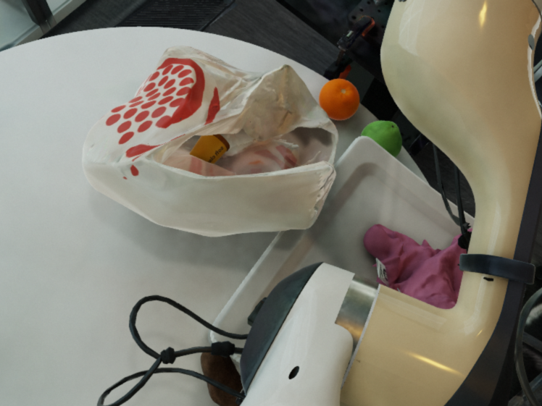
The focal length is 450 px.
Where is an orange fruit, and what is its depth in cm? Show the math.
Location: (335, 100)
Endpoints: (318, 99), (359, 99)
Apparent size = 359 - 318 = 41 px
Actual size: about 7.3 cm
Distance from the camera = focal length * actual size / apparent size = 450 * 7.3 / 41 = 80.1 cm
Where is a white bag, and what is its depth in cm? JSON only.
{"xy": [254, 181], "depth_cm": 43.6}
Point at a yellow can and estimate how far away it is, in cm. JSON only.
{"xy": [211, 147], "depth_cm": 70.4}
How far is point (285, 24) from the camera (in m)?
1.828
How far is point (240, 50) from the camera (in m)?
0.836
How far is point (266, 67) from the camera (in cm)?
83.9
